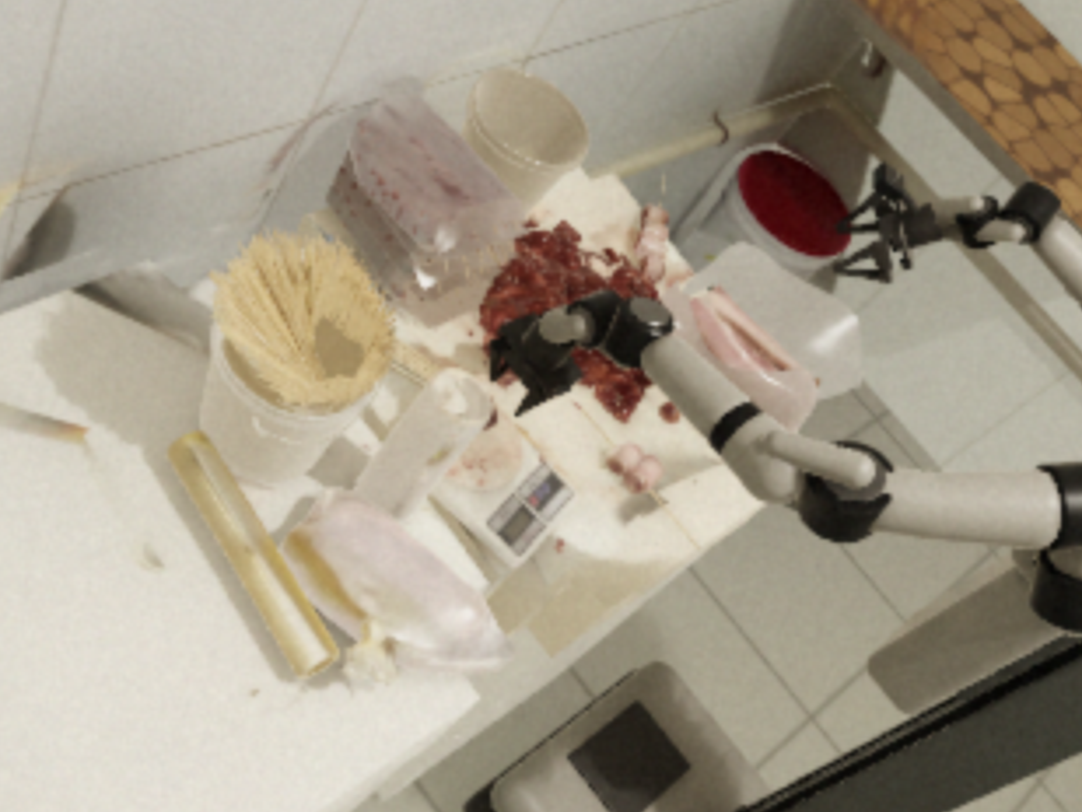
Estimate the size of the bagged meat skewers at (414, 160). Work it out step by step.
Actual size ≈ 23.4 cm
Edges: (371, 108), (484, 244)
Apparent size = √((484 - 371)² + (244 - 108)²) = 177 px
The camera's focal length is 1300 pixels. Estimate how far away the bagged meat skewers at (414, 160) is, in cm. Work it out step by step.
Depth = focal length × actual size / apparent size = 1300 × 23.4 / 177 = 171.9 cm
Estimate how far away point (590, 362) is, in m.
1.79
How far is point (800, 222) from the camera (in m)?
2.99
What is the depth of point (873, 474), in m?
1.27
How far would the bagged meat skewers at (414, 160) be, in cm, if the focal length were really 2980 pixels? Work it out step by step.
Depth = focal length × actual size / apparent size = 2980 × 23.4 / 177 = 394.0 cm
